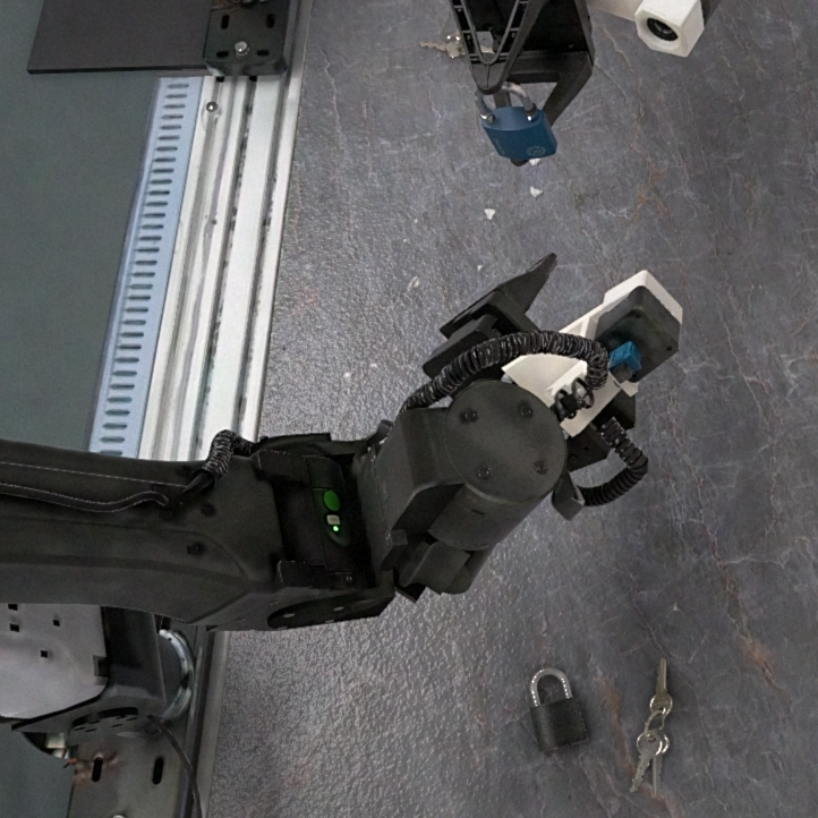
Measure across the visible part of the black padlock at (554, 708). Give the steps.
True size ≈ 5.2 cm
Edge pixels: (544, 667), (564, 746)
Apparent size = √((564 - 544)² + (746 - 667)²) = 81 px
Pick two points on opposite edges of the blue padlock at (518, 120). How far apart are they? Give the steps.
True size ≈ 3.6 cm
Edge pixels: (487, 134), (542, 110)
Apparent size = √((542 - 487)² + (134 - 110)²) = 60 px
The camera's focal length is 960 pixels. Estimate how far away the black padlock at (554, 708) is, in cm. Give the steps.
Distance = focal length × true size / apparent size = 960 × 5.2 / 81 = 61.6 cm
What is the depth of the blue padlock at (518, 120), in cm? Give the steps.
Distance = focal length × true size / apparent size = 960 × 3.6 / 60 = 57.6 cm
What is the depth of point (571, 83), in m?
0.591
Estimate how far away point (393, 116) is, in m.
0.816
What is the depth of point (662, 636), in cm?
64.6
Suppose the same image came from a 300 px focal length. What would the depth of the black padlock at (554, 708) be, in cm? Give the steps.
Distance = focal length × true size / apparent size = 300 × 5.2 / 81 = 19.3 cm
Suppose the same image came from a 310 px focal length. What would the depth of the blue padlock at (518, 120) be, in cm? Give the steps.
Distance = focal length × true size / apparent size = 310 × 3.6 / 60 = 18.6 cm
